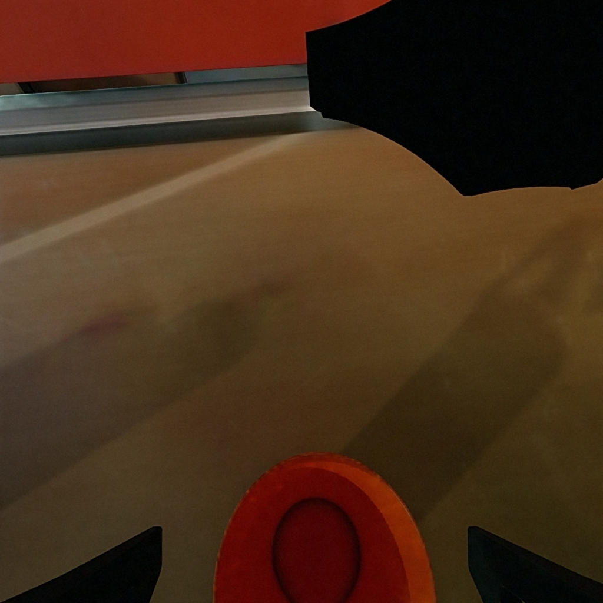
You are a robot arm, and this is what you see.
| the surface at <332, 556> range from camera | 0.16 m |
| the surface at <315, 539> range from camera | 0.17 m |
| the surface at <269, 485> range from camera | 0.13 m |
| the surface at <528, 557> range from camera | 0.07 m |
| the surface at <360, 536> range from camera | 0.17 m |
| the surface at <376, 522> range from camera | 0.14 m |
